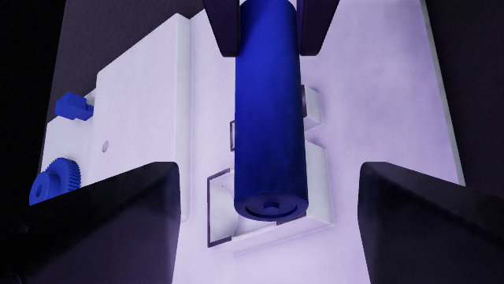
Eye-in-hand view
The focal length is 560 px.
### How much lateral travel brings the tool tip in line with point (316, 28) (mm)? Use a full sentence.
Seen from the wrist camera, point (316, 28) is offset from the fingertips by 11 mm right.

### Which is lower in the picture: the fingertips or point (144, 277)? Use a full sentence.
Point (144, 277) is lower in the picture.

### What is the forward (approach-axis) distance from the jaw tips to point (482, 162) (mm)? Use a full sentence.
Along the tool axis, point (482, 162) sits beyond the tool tip by 125 mm.

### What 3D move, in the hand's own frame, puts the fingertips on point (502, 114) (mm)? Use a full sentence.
In the end effector's own frame, reaching point (502, 114) takes a move of 97 mm right, 21 mm down and 130 mm forward.

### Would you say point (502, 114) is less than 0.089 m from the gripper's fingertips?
No.

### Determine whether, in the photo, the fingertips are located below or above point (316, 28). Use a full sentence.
The fingertips appear below point (316, 28) in the photo.

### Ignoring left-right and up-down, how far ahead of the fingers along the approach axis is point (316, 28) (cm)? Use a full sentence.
The axial distance from the jaws to point (316, 28) is 3.3 cm.

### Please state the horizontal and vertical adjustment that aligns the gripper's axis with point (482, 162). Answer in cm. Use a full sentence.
Aligning the claw with point (482, 162) in the tool frame takes 8.9 cm right and 3.9 cm down.

